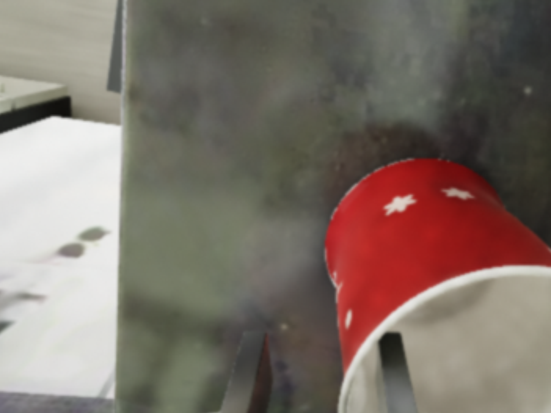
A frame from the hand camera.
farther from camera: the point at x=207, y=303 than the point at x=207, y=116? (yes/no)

yes

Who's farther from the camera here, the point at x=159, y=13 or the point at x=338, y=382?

The point at x=338, y=382.

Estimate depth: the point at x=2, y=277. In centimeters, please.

Somewhere near 45.0 cm.

